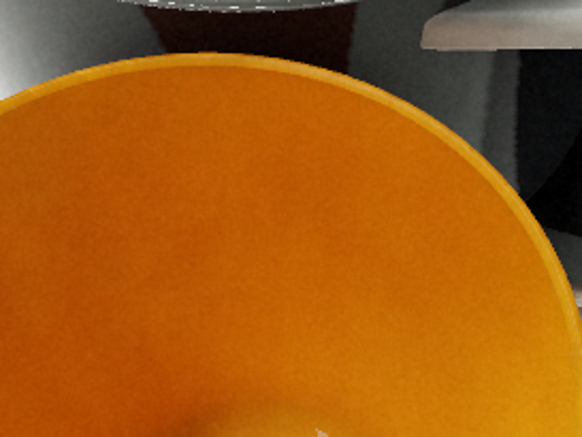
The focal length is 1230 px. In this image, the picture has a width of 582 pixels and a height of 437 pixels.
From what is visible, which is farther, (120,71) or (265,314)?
(265,314)

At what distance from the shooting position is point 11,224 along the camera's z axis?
0.144m

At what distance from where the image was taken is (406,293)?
15.1cm

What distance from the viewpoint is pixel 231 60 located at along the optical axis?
0.134 metres

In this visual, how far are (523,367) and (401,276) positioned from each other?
0.96 inches

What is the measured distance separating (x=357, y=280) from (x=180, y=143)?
2.9 cm

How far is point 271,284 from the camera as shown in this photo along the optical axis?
0.164 metres

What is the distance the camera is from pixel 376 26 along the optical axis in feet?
0.459

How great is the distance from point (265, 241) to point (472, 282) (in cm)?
3.1

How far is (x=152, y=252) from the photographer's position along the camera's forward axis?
0.158 metres

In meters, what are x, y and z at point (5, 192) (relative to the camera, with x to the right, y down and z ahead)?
(-0.032, -0.003, 0.141)

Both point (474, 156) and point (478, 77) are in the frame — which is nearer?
point (474, 156)

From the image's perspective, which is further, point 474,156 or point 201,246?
point 201,246

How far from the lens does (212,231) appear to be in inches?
6.16

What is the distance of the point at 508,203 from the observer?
0.122m

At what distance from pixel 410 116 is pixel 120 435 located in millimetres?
75

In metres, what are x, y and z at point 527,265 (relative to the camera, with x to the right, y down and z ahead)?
(0.024, 0.005, 0.123)

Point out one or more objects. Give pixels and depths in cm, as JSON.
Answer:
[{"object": "orange cup", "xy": [173, 331], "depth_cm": 17.0}]
